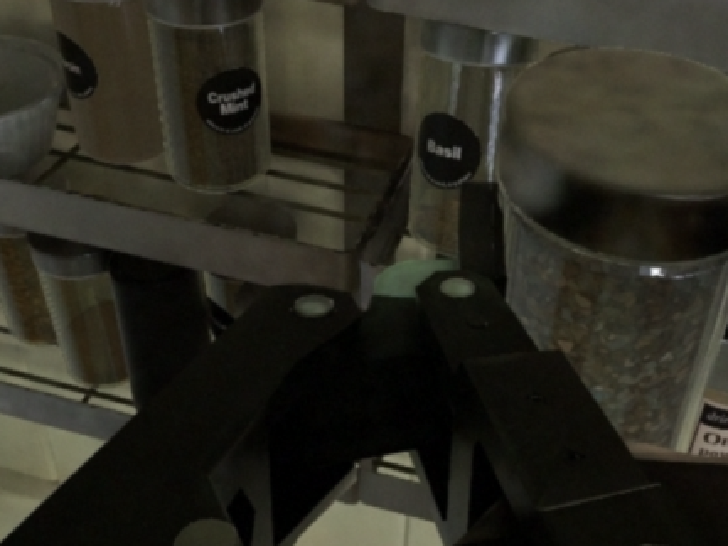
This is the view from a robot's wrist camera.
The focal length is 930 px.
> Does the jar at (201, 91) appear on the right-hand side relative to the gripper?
no
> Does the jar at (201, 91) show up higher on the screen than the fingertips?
yes
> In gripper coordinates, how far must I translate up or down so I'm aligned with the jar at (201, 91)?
down by 3.2 cm
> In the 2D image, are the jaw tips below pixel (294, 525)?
no
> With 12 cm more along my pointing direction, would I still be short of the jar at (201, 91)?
yes
